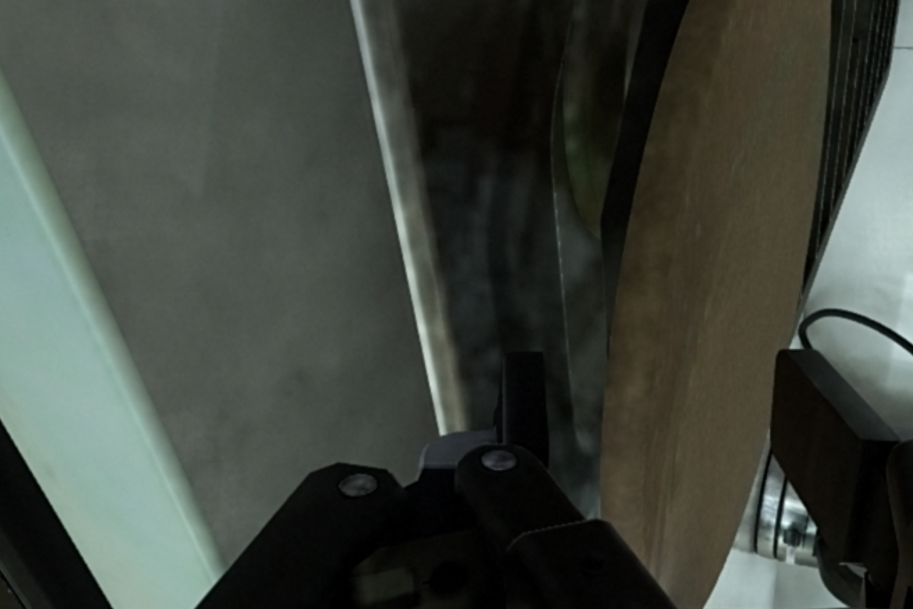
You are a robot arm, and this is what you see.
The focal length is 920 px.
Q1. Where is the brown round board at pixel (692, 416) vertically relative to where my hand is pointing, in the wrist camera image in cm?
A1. 1.6 cm down.

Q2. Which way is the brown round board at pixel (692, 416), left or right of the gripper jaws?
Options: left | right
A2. right

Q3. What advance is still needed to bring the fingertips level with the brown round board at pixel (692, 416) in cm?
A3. 1.9 cm.

